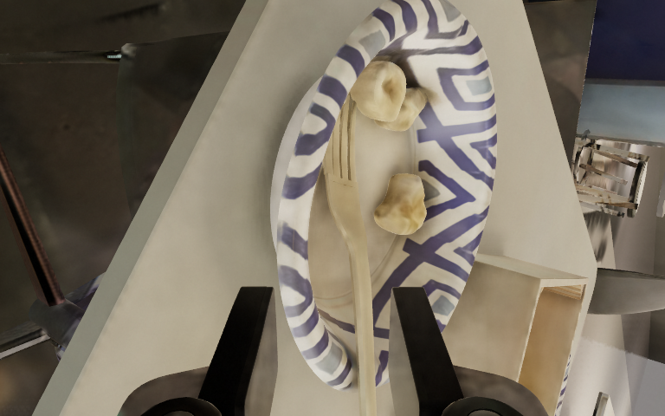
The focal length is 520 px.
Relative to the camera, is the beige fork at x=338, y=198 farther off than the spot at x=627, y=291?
No
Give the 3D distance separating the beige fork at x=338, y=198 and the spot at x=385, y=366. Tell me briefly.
7.1 cm
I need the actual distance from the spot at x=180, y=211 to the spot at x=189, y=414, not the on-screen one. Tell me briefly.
My estimate is 9.6 cm.
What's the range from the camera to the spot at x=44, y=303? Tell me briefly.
Close to 77.0 cm.
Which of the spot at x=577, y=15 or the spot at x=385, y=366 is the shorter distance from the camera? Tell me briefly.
The spot at x=385, y=366, by the look of it.
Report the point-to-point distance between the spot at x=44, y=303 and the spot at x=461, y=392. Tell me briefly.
Approximately 83.5 cm.
